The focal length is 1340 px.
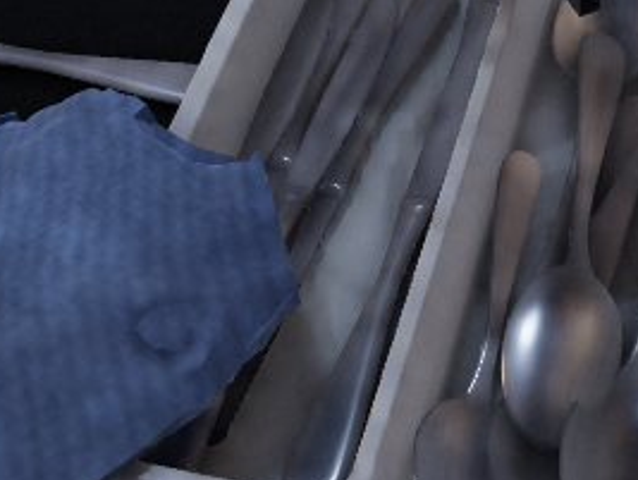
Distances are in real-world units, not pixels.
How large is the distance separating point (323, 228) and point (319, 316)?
0.03 m

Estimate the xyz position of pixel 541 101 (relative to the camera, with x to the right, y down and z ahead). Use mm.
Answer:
(84, -52, 501)

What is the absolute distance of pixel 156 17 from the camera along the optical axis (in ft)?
1.83

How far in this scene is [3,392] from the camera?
383 mm

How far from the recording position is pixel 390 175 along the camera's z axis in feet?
1.60

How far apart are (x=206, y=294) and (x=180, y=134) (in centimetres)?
8.1

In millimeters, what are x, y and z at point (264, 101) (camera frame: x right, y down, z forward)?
(-20, -52, 504)

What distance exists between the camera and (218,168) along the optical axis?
42.6 centimetres

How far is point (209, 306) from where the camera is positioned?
394 millimetres

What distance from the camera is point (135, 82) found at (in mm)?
529

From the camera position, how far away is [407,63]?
0.51 m

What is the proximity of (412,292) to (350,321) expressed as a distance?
0.164ft

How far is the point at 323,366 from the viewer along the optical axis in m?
0.45

